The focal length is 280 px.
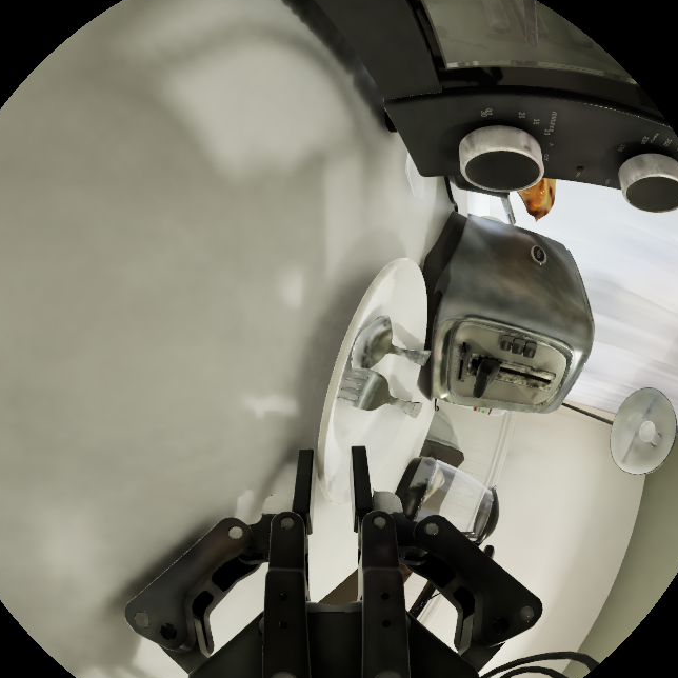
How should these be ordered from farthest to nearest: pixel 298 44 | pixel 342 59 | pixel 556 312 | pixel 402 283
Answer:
pixel 556 312, pixel 402 283, pixel 342 59, pixel 298 44

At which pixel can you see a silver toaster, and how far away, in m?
[499, 273], 0.243 m

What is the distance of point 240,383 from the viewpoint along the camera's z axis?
0.299 ft

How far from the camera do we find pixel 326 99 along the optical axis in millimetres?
92

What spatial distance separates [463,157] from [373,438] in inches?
7.98

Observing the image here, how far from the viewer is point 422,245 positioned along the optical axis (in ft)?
0.842

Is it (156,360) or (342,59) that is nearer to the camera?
(156,360)

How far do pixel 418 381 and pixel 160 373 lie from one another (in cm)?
29.1

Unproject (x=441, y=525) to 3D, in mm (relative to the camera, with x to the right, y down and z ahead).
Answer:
(37, 65, 80)

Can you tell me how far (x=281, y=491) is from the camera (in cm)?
12.7

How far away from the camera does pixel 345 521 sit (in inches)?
9.58

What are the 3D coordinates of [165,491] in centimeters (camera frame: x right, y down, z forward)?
(-5.4, 4.7, 6.7)

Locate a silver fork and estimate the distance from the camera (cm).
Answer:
[376, 392], 19.0 cm

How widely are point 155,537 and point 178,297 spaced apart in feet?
0.258

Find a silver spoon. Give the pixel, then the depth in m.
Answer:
(376, 336), 0.173 m

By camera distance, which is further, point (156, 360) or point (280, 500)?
point (280, 500)

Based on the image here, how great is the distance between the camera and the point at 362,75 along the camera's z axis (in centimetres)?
10.8

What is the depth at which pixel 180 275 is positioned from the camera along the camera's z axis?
64 millimetres

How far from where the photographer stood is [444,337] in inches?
10.15

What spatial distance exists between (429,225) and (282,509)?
0.907 ft
